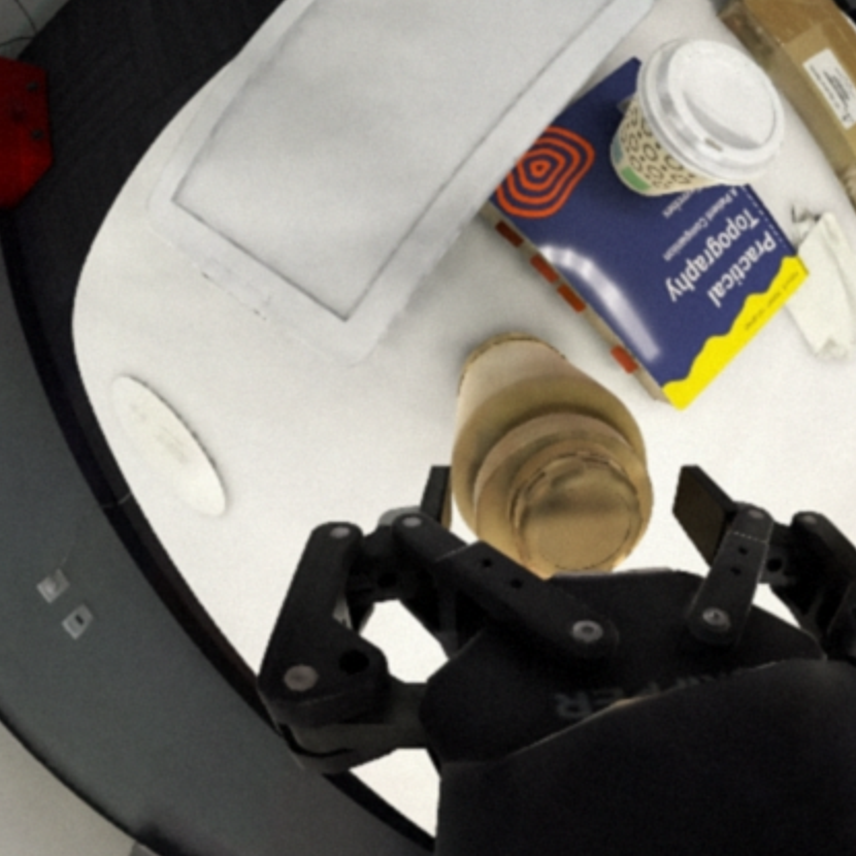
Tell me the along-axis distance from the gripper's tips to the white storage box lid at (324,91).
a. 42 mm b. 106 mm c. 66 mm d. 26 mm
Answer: b
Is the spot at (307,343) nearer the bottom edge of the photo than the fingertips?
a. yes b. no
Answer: b
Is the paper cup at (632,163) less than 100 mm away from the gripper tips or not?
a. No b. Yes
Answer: a
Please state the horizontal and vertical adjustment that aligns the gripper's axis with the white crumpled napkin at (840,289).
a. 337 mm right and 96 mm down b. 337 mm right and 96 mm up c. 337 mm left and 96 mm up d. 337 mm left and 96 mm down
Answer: b
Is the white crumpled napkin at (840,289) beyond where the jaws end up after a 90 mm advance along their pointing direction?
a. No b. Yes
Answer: b
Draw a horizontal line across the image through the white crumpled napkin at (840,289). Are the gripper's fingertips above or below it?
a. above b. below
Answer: b
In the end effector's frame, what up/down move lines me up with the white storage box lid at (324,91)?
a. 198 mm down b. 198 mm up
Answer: b
